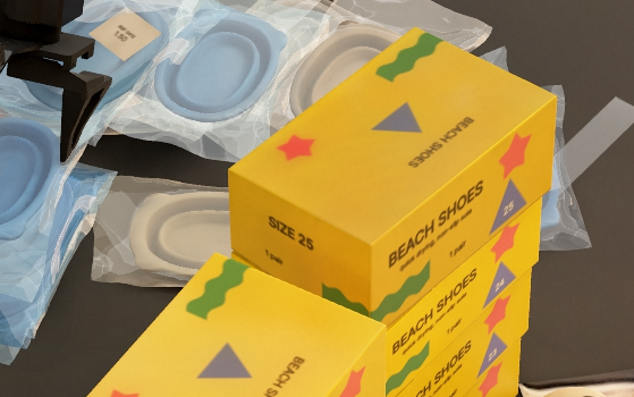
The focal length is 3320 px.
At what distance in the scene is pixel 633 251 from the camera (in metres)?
2.794

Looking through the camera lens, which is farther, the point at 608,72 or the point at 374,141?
the point at 608,72

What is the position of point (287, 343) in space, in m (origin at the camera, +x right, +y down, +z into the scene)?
(-0.020, 0.099, 2.285)

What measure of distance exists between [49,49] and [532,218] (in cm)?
44.8

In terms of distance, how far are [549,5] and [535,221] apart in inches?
20.44

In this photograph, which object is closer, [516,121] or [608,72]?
[516,121]

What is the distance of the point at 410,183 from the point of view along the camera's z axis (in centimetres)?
236.8

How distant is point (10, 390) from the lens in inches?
106.11

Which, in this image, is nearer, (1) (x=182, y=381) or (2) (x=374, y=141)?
(1) (x=182, y=381)

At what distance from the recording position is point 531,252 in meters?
2.541

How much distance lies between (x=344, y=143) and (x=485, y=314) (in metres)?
0.213

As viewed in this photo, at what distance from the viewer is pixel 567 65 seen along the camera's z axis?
9.671ft

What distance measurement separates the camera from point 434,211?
93.27 inches

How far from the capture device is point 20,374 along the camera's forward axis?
2707 millimetres

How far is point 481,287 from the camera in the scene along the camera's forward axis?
8.196ft

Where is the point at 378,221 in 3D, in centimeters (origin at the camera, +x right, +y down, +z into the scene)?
(4.3, 1.6, 234.0)

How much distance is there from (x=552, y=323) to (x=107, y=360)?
0.368 meters

